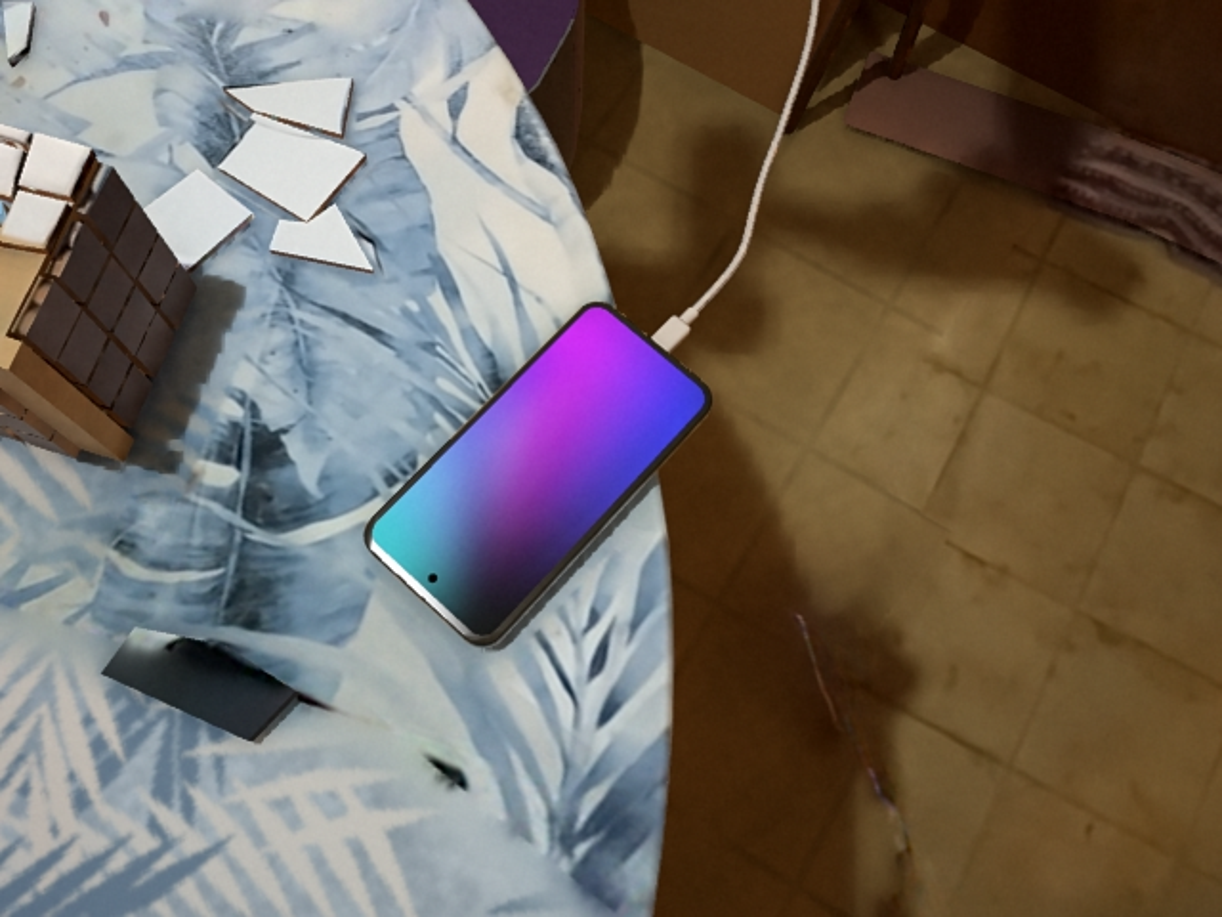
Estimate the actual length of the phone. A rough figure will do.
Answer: The estimate for the length of the phone is 6 inches.
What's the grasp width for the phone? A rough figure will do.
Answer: Edge to edge, the phone spans 3 inches.
